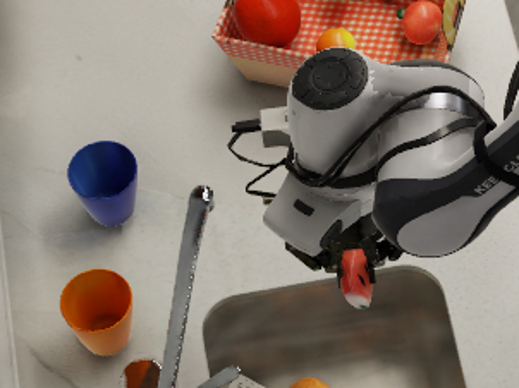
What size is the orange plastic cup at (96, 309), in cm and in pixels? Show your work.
Actual size ≈ 9.1 cm
Endpoints: (96, 269), (96, 353)
Apparent size = 353 - 269 = 84 px
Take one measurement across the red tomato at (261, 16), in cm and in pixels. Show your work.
Actual size ≈ 7.5 cm
Endpoints: (234, 16), (300, 16)
Apparent size = 300 - 234 = 66 px
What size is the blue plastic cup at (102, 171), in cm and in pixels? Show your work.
Actual size ≈ 9.4 cm
Endpoints: (102, 141), (102, 224)
Apparent size = 224 - 141 = 83 px
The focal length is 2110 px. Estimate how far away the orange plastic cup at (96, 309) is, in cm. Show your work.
Depth = focal length × actual size / apparent size = 2110 × 9.1 / 84 = 228.6 cm
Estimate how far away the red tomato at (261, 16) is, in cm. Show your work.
Depth = focal length × actual size / apparent size = 2110 × 7.5 / 66 = 239.8 cm
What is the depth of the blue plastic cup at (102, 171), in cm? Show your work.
Depth = focal length × actual size / apparent size = 2110 × 9.4 / 83 = 239.0 cm
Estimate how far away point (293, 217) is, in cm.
199.2
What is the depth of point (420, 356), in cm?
243.5
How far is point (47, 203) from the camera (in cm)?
241.6
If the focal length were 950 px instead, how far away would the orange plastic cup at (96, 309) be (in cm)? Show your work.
Depth = focal length × actual size / apparent size = 950 × 9.1 / 84 = 102.9 cm
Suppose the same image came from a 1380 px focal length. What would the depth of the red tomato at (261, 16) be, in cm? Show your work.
Depth = focal length × actual size / apparent size = 1380 × 7.5 / 66 = 156.8 cm
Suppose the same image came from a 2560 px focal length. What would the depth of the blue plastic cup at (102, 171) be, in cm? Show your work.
Depth = focal length × actual size / apparent size = 2560 × 9.4 / 83 = 289.9 cm
